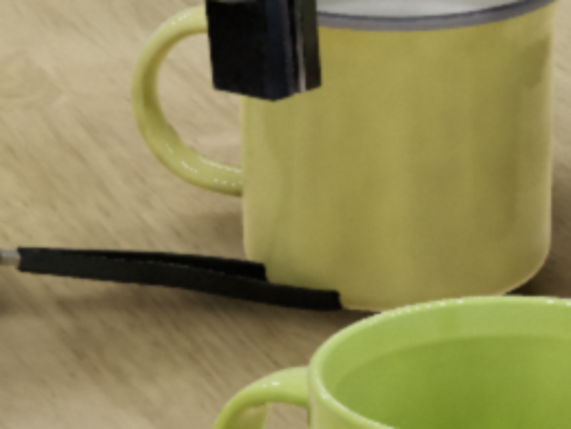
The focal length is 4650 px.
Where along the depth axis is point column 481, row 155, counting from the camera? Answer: 4.1 feet
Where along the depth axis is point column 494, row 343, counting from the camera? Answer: 3.3 feet
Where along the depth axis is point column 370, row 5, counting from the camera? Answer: 4.3 feet
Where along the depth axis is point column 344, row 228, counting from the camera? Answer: 4.1 feet
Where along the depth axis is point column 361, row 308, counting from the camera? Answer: 4.1 feet
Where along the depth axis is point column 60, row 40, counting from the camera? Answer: 4.9 feet
